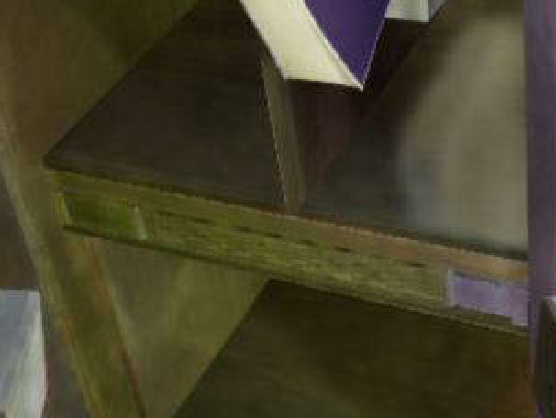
Prompt: Figure out whether the spot at (358, 99) or the spot at (233, 352) is nearer the camera.
Response: the spot at (358, 99)

Prompt: camera to the spot at (534, 132) distance pls
A rough figure will do. Don't use digits.
Response: forty-one centimetres

Prompt: Tell me how far into the scene the spot at (70, 81) sits, measured from the camera. A rough figure will do. Don't use digits.
Response: fifty-six centimetres

Prompt: From the camera, how far is the spot at (342, 277)? A rough figure will do. Don't use digits.
Response: fifty centimetres

Prompt: Report the depth value at the spot at (237, 44). A rough figure will do. Don't use digits.
Response: sixty centimetres

